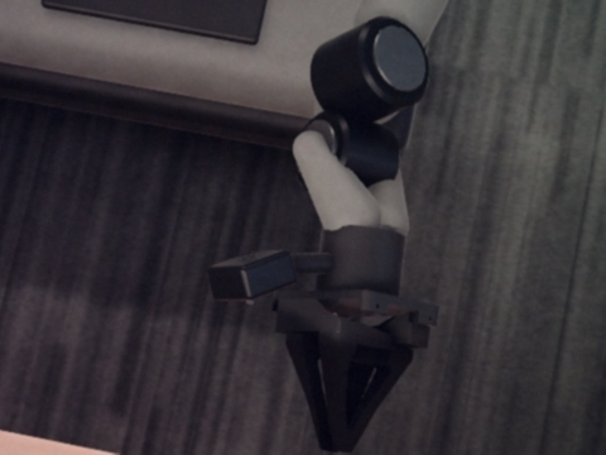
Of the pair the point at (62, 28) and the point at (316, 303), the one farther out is the point at (62, 28).
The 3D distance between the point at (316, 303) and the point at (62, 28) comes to 0.62 m.
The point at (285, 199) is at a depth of 2.09 m.
